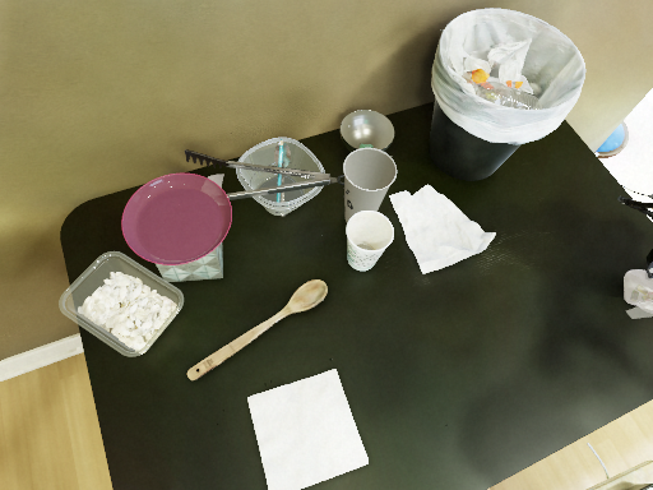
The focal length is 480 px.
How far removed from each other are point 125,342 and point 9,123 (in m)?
0.408

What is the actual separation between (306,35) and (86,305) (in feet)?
2.073

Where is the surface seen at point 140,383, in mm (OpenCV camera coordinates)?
(-324, 242, 832)

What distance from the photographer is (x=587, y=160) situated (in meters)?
1.151

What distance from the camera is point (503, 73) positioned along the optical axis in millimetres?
954

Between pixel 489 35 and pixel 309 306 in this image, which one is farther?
pixel 489 35

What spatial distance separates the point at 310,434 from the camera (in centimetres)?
80.9

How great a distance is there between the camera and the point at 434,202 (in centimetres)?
105.7

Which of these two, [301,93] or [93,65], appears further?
[301,93]

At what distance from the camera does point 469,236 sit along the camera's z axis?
1.012 m

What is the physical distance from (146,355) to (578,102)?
1.480 meters

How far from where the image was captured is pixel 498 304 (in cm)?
95.3

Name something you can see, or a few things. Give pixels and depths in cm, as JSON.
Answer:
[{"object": "flat white napkin", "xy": [290, 433], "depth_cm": 80.5}, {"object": "wooden spoon", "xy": [310, 296], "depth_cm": 92.4}, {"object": "patterned paper cup", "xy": [366, 236], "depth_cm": 96.7}, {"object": "magenta plastic plate", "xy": [167, 220], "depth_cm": 84.4}, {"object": "crumpled white tissue", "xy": [422, 221], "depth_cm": 102.7}]

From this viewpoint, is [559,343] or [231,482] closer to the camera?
[231,482]

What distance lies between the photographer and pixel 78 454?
1396 millimetres

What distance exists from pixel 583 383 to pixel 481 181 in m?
0.470

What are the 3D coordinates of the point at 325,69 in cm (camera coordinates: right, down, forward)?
(-0.1, -35.4, 96.3)

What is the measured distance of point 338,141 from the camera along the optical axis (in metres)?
1.124
